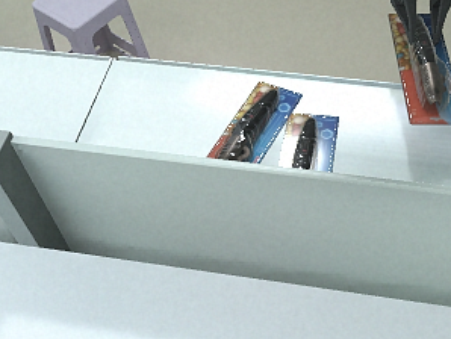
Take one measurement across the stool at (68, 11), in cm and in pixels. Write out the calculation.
Actual span ≈ 38.3 cm
Edge pixels: (33, 9), (133, 15)
Apparent span = √((133 − 33)² + (15 − 9)²) = 100 px
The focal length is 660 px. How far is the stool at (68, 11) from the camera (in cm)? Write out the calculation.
Depth = focal length × actual span / apparent span = 660 × 38.3 / 100 = 252.8 cm
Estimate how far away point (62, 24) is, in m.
2.509
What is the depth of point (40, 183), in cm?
82.4
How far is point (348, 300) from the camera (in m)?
0.793
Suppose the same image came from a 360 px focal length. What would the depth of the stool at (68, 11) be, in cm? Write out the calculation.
Depth = focal length × actual span / apparent span = 360 × 38.3 / 100 = 137.9 cm
